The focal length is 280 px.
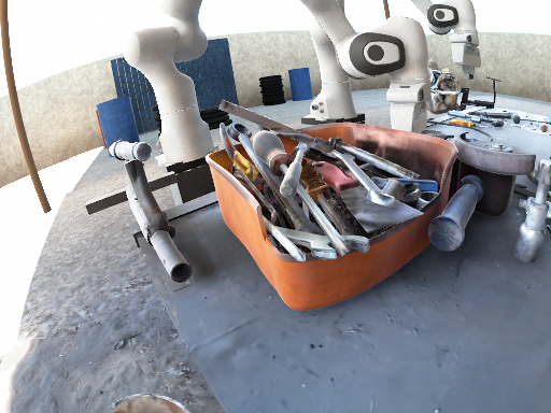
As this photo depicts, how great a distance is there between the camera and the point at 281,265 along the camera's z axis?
21.6 cm

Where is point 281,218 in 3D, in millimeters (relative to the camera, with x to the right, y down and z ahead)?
(7, 14, 332)

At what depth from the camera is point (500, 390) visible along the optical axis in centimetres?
12.2

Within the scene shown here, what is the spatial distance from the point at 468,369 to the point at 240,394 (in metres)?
0.167

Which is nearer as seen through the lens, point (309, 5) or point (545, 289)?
point (545, 289)

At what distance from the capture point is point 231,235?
0.387 m

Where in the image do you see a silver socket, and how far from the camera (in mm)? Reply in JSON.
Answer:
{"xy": [535, 212], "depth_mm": 203}

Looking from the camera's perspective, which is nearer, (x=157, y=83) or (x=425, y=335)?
(x=425, y=335)

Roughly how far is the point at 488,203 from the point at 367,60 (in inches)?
12.89

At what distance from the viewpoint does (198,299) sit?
27.3 cm

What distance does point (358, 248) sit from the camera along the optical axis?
0.601 feet

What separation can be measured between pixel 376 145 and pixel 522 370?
14.32 inches

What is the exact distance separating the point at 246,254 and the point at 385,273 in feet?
0.544

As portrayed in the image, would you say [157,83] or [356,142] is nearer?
[356,142]

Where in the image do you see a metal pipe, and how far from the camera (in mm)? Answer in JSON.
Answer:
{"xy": [149, 217], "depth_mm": 342}

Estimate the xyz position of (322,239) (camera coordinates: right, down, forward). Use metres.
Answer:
(0.035, 0.024, 0.207)

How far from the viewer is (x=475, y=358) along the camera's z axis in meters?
0.154

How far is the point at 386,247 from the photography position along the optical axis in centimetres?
22.9

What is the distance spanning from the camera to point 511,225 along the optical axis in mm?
286
